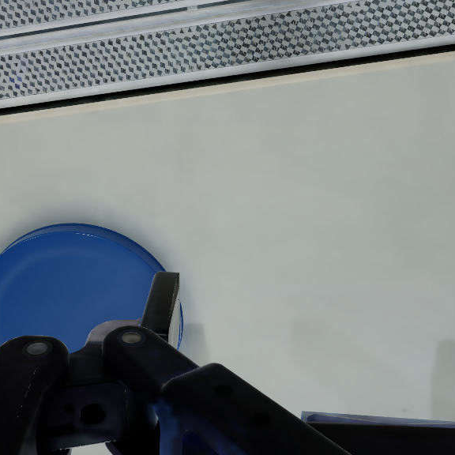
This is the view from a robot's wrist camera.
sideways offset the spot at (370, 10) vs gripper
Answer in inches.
2.2 inches right
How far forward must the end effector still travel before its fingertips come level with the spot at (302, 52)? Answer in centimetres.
20.1 centimetres
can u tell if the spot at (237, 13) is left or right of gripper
left
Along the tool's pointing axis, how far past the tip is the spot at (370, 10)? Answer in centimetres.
19.9 centimetres
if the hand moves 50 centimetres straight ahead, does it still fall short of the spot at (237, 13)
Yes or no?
no
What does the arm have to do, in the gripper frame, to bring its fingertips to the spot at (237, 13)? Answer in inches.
1.0 inches left, 3.6 inches up, 7.8 inches forward
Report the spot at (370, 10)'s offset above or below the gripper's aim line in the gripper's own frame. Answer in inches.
3.7 inches up
